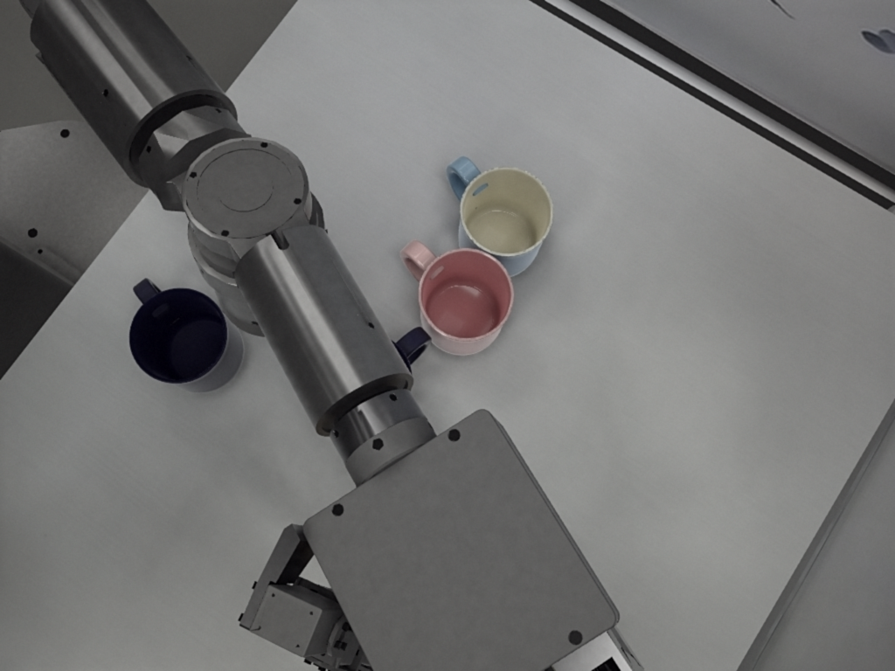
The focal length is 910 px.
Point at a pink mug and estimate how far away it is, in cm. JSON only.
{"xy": [455, 308], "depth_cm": 85.4}
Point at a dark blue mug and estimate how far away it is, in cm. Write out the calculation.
Location: (175, 347)
Opposite edges: (131, 325), (243, 353)
Size in the image = sqrt((243 - 131)^2 + (353 - 325)^2) = 115 px
Physical size: about 10.3 cm
Depth = focal length * physical size / size in the image = 910 * 10.3 / 115 = 81.5 cm
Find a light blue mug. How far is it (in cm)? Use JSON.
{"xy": [494, 219], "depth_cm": 87.1}
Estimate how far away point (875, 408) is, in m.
0.853
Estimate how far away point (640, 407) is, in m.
0.848
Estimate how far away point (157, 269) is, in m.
0.860
